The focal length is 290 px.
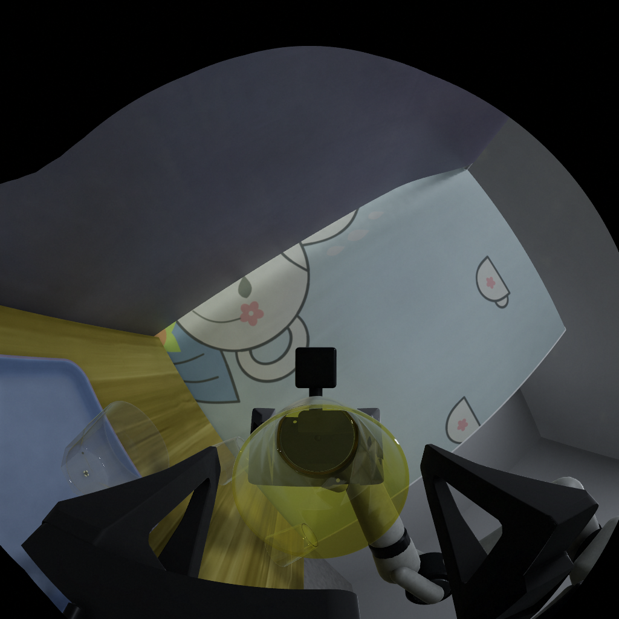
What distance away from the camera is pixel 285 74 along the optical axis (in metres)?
0.210

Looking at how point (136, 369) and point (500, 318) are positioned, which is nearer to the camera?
point (136, 369)

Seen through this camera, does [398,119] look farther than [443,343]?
No

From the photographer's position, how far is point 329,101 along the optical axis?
0.902 feet

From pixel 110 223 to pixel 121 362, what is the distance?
0.260 metres

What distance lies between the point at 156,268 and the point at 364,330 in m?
0.452

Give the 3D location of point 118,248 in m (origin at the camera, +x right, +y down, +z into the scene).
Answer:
(-0.222, -0.071, 0.289)

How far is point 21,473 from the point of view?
0.430 feet

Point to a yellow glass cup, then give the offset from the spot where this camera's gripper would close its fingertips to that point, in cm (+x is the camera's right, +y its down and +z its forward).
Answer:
[318, 446], offset (0.1, 3.0, 7.6)

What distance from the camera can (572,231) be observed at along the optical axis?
1.152 meters

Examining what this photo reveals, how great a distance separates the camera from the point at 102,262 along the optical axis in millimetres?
288

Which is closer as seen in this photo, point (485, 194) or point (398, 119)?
point (398, 119)

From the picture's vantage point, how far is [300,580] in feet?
1.306

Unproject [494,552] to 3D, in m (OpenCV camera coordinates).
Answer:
(0.053, 0.070, 0.052)

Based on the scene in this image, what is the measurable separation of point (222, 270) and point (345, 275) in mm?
283

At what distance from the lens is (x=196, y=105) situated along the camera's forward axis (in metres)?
0.192

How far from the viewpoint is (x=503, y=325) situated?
2.198ft

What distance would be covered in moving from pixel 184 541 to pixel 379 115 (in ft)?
1.541
